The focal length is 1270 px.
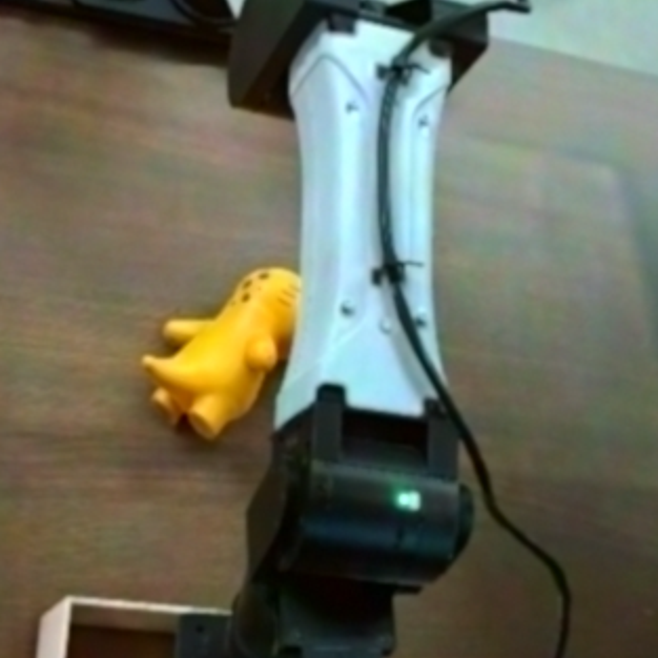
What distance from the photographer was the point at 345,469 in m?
0.507

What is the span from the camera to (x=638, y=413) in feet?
3.429

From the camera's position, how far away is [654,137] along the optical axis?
45.03 inches

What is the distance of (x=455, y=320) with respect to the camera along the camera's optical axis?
1010 millimetres

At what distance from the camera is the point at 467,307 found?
1018mm

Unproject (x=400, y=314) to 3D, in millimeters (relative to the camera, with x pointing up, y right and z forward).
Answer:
(5, 30, 532)

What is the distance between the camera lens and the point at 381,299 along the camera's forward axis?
0.536 metres

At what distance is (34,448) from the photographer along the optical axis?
0.858 metres

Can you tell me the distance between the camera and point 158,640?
0.842 meters

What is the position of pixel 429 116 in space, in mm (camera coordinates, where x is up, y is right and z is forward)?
(92, 45, 573)

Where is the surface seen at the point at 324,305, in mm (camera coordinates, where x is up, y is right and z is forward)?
(9, -1, 536)

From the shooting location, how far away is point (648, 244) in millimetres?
1104
